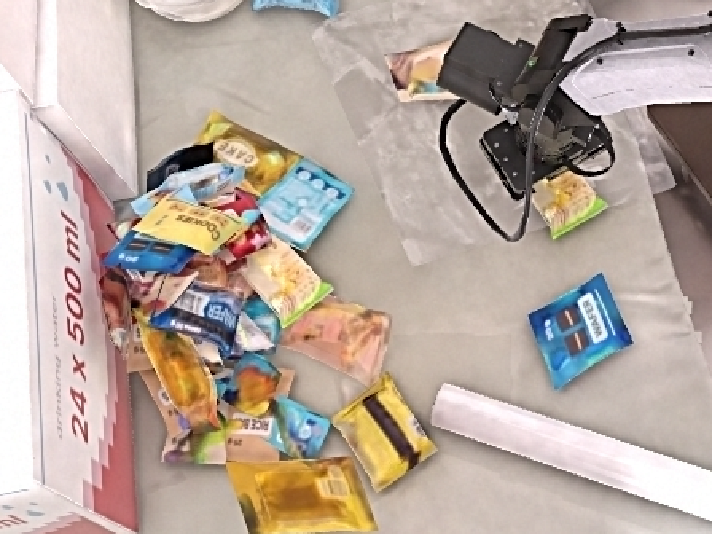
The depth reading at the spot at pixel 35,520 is 1.13 m.
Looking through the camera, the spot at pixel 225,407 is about 1.26 m away.
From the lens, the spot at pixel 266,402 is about 1.24 m away.
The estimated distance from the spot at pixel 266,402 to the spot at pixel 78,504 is 0.21 m.
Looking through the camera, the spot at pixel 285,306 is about 1.27 m away.
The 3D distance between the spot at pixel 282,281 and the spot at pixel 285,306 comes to 0.03 m.
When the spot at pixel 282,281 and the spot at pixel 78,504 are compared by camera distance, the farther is the spot at pixel 282,281.
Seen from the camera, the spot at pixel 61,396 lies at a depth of 1.11 m.
